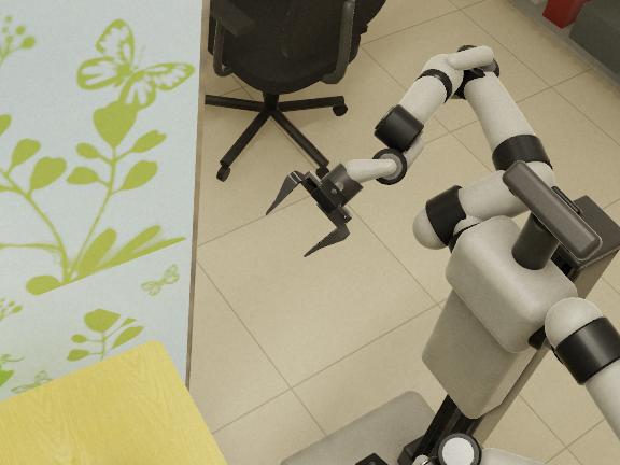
Of the surface at (468, 332) and the surface at (265, 111), which one is farther from the camera?
The surface at (265, 111), it's more distant.

Give me the range from the camera to the surface at (191, 414).
Somewhere near 5.2 ft.

How far off is the surface at (265, 111) from the surface at (468, 332)?
I get 5.8 ft.

Give me the depth of the surface at (318, 383).
8.2 ft.

What depth does the camera see the surface at (615, 440) at?
Somewhere near 8.3 ft.

camera to the surface at (356, 11) longer than camera to the surface at (405, 108)?
yes

Any idea how far the surface at (615, 440) is from the surface at (318, 383)?
Roughly 3.0 ft.

What's the length of the vector from the surface at (356, 11) to the surface at (191, 414)?
I get 4.9 ft.

